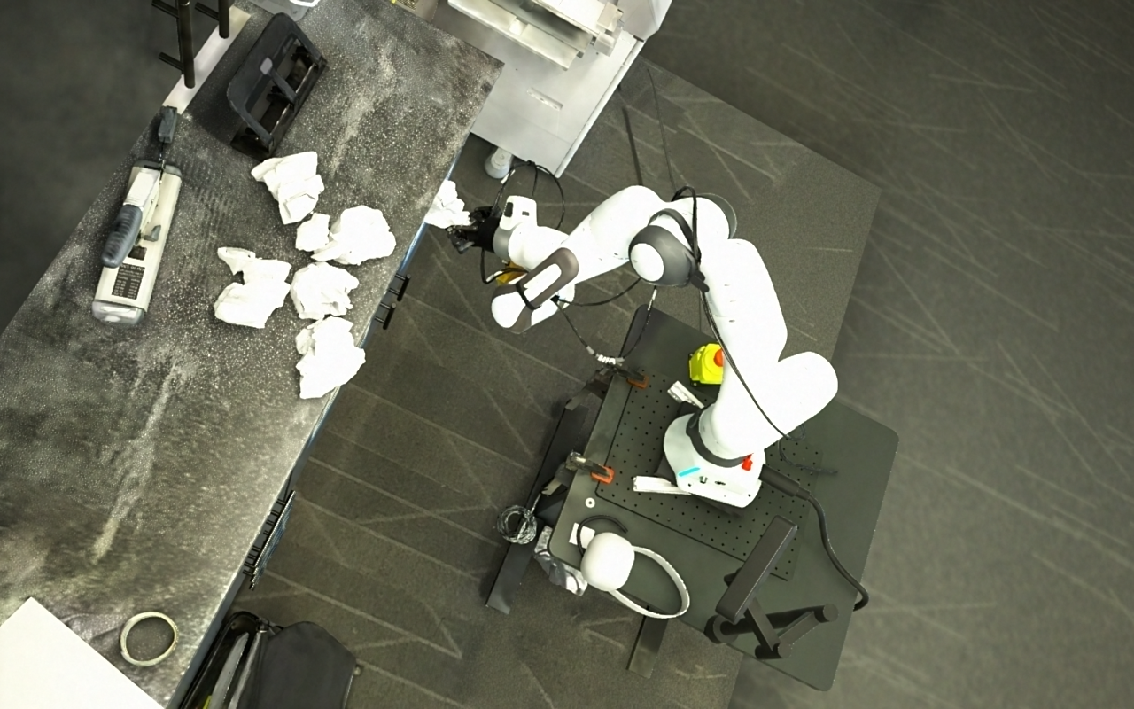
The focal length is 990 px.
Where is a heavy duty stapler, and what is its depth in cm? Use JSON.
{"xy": [133, 273], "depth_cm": 175.2}
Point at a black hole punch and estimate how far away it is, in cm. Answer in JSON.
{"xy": [277, 80], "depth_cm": 188.3}
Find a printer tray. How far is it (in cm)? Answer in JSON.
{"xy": [519, 34], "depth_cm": 213.0}
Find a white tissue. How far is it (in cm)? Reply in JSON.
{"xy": [299, 190], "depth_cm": 184.9}
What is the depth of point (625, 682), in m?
2.692
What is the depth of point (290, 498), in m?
1.836
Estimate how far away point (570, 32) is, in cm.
222.1
